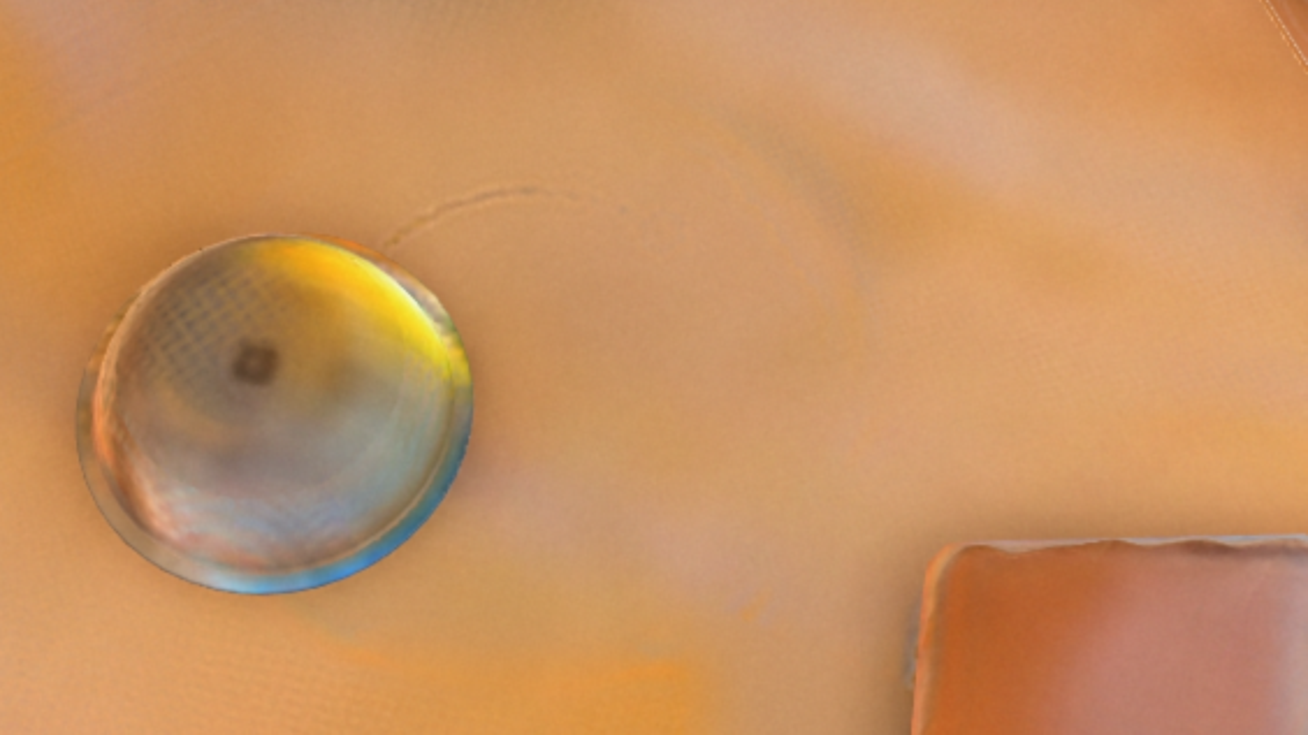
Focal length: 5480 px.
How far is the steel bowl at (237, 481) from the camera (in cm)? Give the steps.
Actual size ≈ 5.7 cm
Edge pixels: (77, 413), (472, 413)
Size in pixels = 472 − 77 = 395 px
Depth = focal length × actual size ÷ size in pixels = 5480 × 5.7 ÷ 395 = 79.1 cm
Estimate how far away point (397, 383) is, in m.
0.767
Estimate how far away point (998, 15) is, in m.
0.802
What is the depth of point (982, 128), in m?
0.793
